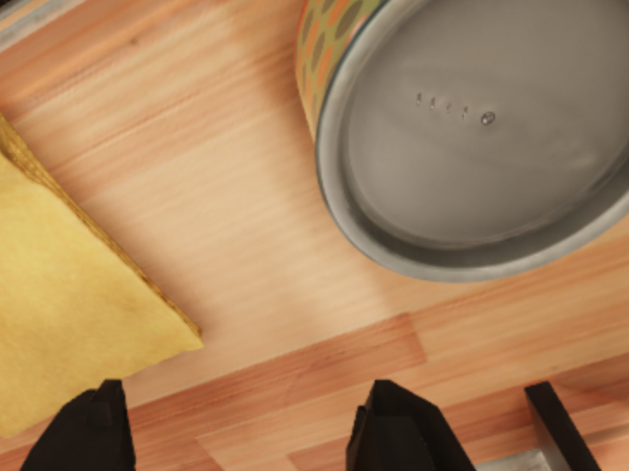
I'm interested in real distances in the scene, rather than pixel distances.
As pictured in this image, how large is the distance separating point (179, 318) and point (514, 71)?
12.3 cm

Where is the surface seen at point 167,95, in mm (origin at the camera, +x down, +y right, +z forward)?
(-37, -40, 150)

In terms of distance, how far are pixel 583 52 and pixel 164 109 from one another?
9.7 centimetres

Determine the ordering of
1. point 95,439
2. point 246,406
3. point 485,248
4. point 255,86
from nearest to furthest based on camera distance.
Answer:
point 95,439, point 485,248, point 255,86, point 246,406

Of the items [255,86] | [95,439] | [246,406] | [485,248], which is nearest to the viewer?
[95,439]

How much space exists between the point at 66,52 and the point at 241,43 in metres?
0.045

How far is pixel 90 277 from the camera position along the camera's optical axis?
0.548 feet

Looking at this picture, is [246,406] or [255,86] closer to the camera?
[255,86]

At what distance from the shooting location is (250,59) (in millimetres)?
148

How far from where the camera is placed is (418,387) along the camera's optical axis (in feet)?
0.754

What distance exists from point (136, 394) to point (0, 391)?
0.167ft

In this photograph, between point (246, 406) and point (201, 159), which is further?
point (246, 406)

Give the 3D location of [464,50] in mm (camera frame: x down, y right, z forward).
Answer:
(-31, 25, 103)

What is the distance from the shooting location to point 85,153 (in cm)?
15.5

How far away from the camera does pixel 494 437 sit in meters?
0.255

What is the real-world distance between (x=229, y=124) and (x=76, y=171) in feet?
0.154

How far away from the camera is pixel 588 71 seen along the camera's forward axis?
109mm

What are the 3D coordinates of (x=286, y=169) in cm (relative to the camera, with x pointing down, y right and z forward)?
(-1.9, -0.9, 16.7)

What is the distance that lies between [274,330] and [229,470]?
9.1 centimetres

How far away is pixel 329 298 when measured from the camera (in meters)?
0.197

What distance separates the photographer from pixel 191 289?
18.8 centimetres

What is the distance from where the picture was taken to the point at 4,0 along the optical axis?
1.959 ft
